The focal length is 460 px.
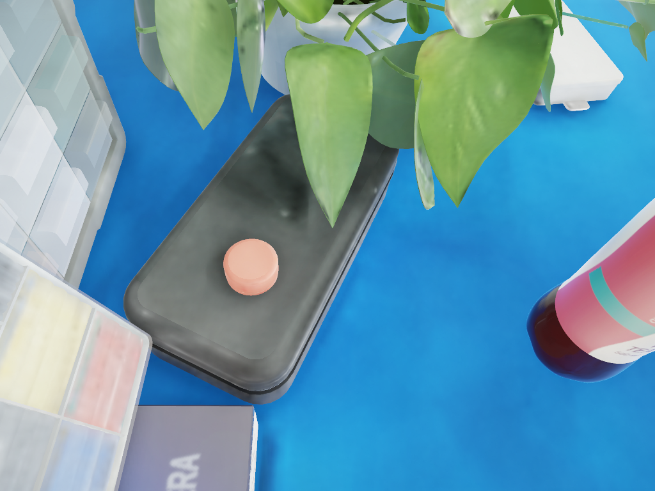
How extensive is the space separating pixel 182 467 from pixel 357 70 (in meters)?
0.226

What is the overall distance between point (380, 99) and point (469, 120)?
2.24 inches

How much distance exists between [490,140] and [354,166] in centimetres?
9.5

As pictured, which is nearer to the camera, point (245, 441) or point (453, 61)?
point (245, 441)

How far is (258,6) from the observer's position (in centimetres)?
26.2

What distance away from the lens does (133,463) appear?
223 mm

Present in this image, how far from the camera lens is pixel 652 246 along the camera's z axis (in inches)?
8.44

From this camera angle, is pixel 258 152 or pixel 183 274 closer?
pixel 183 274

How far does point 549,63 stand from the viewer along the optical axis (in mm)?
306

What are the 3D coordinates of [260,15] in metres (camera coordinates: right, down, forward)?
(-0.039, -0.135, 0.270)

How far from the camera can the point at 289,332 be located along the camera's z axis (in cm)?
24.7

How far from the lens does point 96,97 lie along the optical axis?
33.4cm

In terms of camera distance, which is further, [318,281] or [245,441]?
[318,281]

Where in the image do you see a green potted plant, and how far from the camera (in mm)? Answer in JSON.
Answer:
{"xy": [430, 96], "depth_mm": 266}

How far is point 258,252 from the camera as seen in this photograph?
254 millimetres

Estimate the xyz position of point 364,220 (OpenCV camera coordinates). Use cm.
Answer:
(2.4, -1.7, 30.1)

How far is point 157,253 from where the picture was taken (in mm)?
266

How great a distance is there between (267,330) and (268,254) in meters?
0.042
